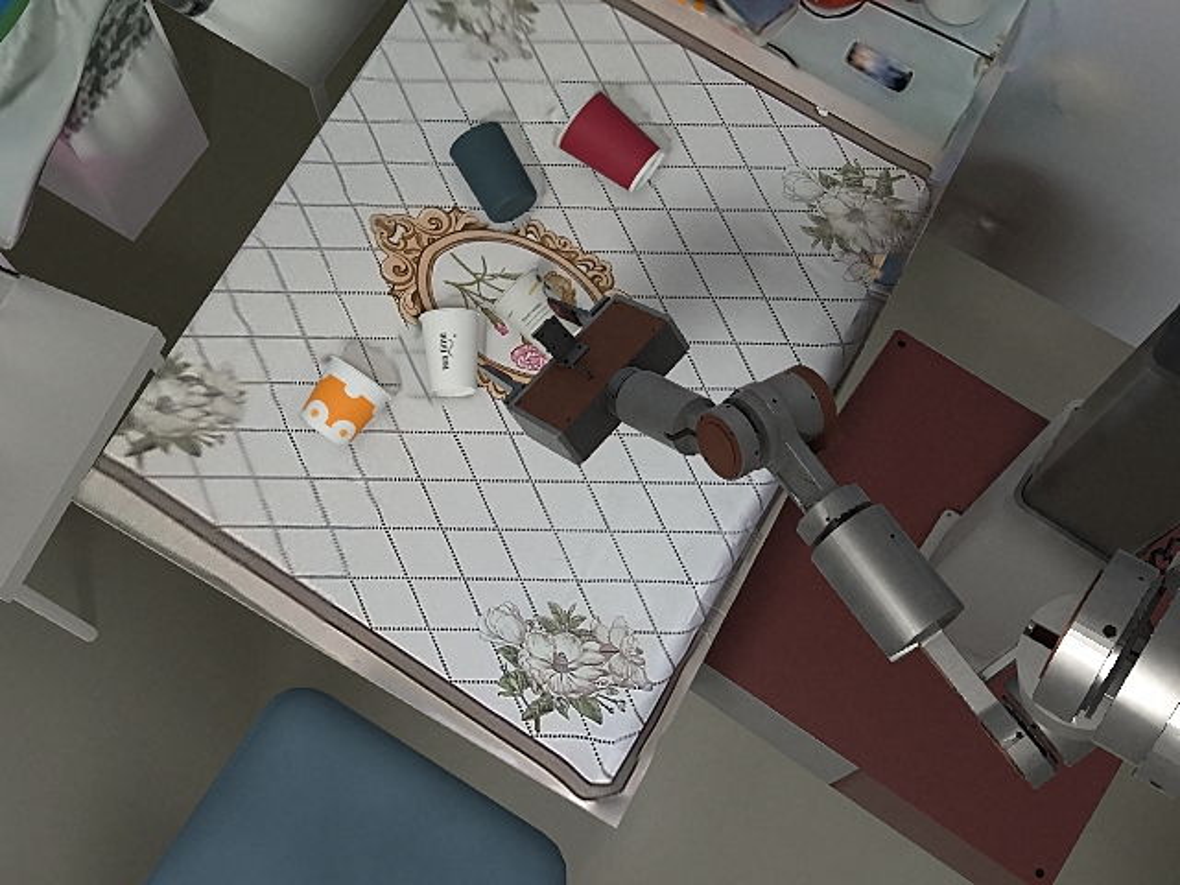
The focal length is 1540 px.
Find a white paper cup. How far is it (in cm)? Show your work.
Position in the image: (458, 353)
Opposite edges: (449, 308), (449, 396)
Size in the image = 396 - 308 = 88 px
Actual size ≈ 10.5 cm
Distance from the camera = focal length × actual size / size in the image = 1540 × 10.5 / 88 = 183.8 cm
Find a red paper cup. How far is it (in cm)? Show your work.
Position in the image: (585, 131)
Opposite edges: (593, 169), (631, 119)
Size in the image = √((631 - 593)² + (169 - 119)²) = 63 px
Actual size ≈ 7.3 cm
Distance from the camera = focal length × actual size / size in the image = 1540 × 7.3 / 63 = 178.4 cm
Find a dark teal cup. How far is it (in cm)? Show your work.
Position in the image: (474, 159)
Opposite edges: (469, 129), (518, 217)
Size in the image = √((518 - 469)² + (217 - 129)²) = 101 px
Actual size ≈ 11.8 cm
Distance from the camera = focal length × actual size / size in the image = 1540 × 11.8 / 101 = 179.9 cm
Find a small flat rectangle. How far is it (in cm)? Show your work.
Position in the image: (884, 69)
Opposite edges: (850, 51), (907, 84)
Size in the image = √((907 - 850)² + (84 - 51)²) = 66 px
Actual size ≈ 8.2 cm
Distance from the camera = focal length × actual size / size in the image = 1540 × 8.2 / 66 = 191.3 cm
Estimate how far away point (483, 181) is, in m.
1.803
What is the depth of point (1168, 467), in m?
1.341
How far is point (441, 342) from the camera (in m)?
1.743
